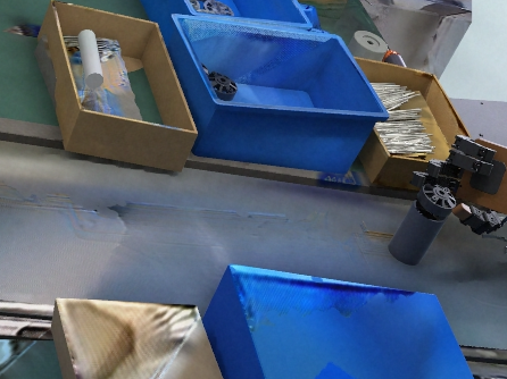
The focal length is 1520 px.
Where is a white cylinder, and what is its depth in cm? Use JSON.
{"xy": [90, 59], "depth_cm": 301.3}
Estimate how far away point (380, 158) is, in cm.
313.6
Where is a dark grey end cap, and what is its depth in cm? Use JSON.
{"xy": [439, 194], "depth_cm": 296.8}
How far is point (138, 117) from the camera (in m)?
3.005
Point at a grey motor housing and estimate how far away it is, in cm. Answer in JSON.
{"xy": [418, 237], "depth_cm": 300.6}
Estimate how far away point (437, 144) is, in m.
3.302
